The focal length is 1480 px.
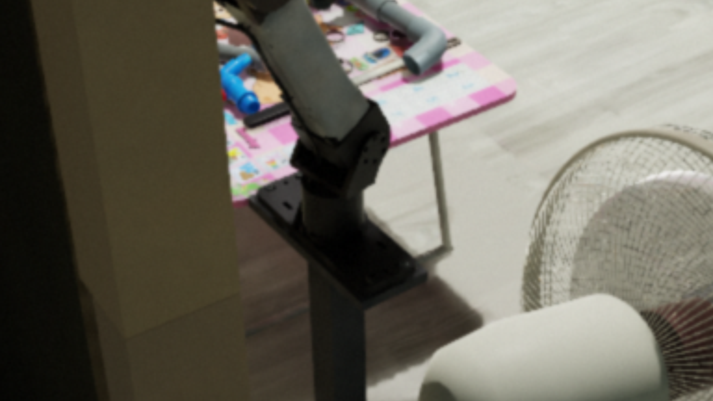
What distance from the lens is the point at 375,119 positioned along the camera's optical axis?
4.692 ft

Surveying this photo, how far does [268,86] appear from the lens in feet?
5.709

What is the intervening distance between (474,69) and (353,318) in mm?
363

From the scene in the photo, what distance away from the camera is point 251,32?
4.257 ft

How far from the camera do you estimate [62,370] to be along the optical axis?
1.289 m

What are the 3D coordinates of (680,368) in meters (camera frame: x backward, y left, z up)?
(-1.151, -0.245, -0.127)

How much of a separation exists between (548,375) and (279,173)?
60.6 centimetres

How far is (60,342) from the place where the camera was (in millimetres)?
1258

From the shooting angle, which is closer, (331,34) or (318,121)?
(318,121)

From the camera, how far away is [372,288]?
1.438m

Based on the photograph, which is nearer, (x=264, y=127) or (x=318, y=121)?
(x=318, y=121)

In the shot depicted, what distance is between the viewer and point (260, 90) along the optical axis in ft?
5.690

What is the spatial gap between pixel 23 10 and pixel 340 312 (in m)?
0.642

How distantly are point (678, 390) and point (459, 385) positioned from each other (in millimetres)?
202

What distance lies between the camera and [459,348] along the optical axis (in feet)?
3.516

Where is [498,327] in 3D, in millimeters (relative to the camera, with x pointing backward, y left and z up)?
(-1092, -103, -93)

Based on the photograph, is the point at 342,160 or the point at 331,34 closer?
the point at 342,160
